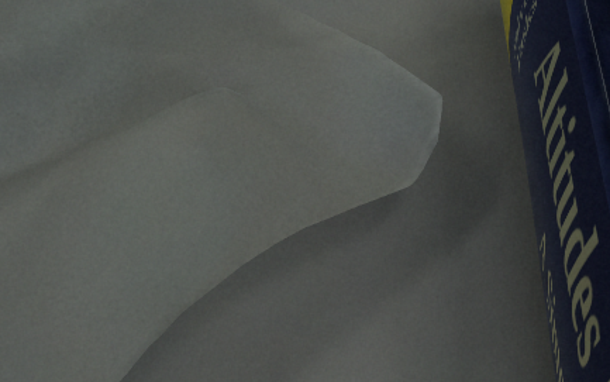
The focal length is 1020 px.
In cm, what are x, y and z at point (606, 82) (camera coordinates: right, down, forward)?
(4.2, -1.5, 14.4)

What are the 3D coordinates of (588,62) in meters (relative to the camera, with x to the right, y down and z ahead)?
(0.040, -0.018, 0.148)

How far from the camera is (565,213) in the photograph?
0.15 metres

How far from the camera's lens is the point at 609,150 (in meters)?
0.14

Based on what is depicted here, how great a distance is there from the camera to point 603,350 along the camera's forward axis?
127mm

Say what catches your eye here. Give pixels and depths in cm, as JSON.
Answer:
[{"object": "white paper towel", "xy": [124, 182], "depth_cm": 17.0}]

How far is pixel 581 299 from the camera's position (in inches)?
5.38

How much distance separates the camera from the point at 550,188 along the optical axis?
0.16 meters

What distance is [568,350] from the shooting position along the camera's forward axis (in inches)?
5.55

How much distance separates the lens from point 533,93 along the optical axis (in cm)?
17.1

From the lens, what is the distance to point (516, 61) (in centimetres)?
18.8
